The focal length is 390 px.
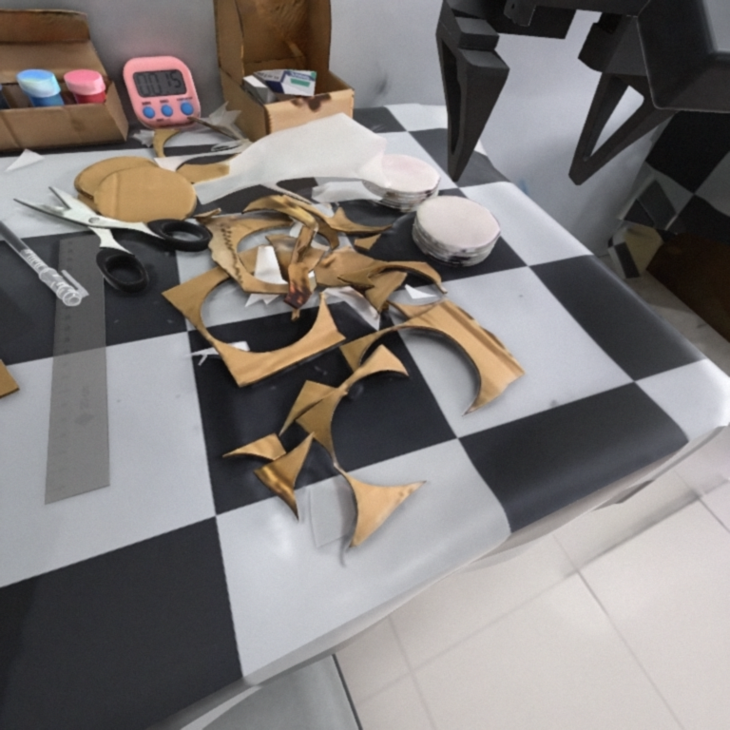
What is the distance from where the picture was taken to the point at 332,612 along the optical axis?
0.587ft

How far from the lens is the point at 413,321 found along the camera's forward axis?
281mm

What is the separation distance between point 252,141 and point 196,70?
0.098m

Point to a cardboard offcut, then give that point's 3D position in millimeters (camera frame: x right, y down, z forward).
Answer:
(251, 368), at (-71, 2, 246)

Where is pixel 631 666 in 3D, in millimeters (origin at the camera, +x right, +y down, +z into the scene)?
(372, 421, 550)

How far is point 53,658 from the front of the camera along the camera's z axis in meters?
0.159

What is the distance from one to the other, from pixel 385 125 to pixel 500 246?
0.797 feet

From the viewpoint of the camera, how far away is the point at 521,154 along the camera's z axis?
70.9 centimetres

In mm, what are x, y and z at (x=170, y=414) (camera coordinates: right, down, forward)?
(-112, 29, 227)

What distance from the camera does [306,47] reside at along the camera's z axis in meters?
0.440

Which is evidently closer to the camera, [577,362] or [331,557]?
[331,557]

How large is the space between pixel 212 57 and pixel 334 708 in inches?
25.87

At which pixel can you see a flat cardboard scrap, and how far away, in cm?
(353,259), 32.1 cm

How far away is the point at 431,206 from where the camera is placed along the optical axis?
0.349 m

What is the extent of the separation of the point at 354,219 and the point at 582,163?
183mm

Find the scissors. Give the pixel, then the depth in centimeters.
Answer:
(76, 206), 32.0 centimeters

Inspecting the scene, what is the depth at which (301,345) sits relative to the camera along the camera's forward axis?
262mm

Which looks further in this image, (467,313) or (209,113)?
(209,113)

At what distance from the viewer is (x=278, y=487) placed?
0.204 metres

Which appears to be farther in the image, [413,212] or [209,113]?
[209,113]
